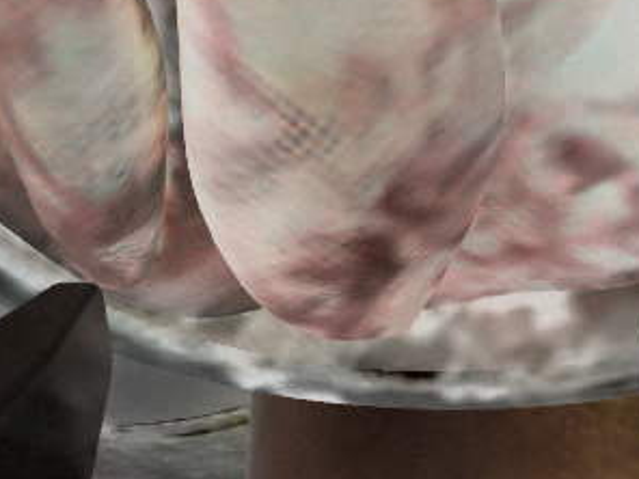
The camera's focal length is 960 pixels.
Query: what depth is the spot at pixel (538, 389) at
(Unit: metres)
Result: Roughly 0.175 m
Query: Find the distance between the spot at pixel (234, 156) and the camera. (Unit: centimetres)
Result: Roughly 11.3 cm
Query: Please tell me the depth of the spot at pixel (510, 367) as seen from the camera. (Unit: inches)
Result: Roughly 6.9 in
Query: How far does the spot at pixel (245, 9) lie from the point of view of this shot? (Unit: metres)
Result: Roughly 0.094 m
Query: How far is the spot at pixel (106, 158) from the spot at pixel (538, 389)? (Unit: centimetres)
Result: Roughly 9.6 cm
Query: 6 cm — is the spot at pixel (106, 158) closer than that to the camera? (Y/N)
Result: N
